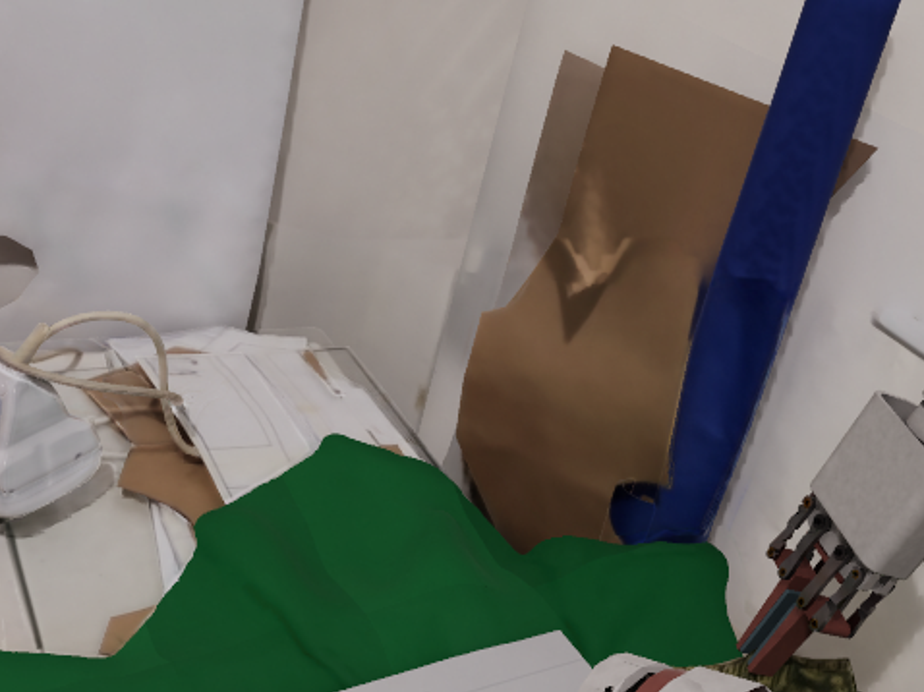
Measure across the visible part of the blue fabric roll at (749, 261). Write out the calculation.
Physical span ≈ 7.1 cm
Endpoints: (721, 250), (801, 282)
Span in the image = √((801 - 721)² + (282 - 250)²) = 86 px
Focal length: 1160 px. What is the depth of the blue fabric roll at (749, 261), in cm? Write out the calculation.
Distance = focal length × physical span / span in the image = 1160 × 7.1 / 86 = 95.8 cm
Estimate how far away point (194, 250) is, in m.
1.280
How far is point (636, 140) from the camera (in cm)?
106.9
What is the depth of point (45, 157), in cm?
115.2
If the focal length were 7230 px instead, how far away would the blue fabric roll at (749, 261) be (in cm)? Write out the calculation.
Distance = focal length × physical span / span in the image = 7230 × 7.1 / 86 = 596.9 cm
